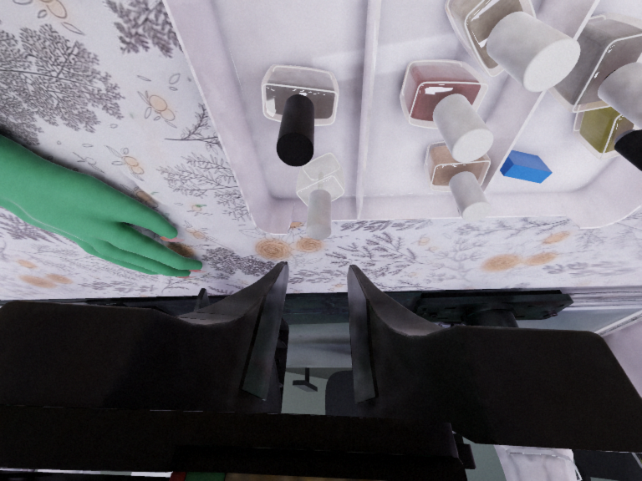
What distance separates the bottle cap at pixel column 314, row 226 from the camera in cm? 14.8 centimetres
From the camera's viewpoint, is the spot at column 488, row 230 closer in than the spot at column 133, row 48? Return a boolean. false
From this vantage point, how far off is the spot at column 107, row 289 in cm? 37.4 centimetres
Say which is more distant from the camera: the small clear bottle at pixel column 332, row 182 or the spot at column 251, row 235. the spot at column 251, row 235
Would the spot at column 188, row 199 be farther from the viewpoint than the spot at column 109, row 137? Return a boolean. true
